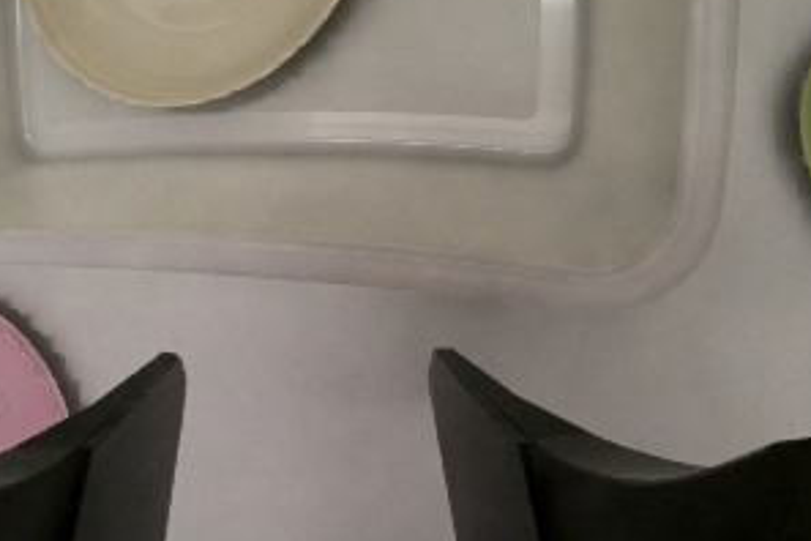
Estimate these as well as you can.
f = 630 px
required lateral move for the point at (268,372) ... left
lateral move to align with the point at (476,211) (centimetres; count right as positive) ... +6
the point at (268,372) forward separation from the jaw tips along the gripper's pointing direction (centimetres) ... 12
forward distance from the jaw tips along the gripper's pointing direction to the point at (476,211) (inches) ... 3
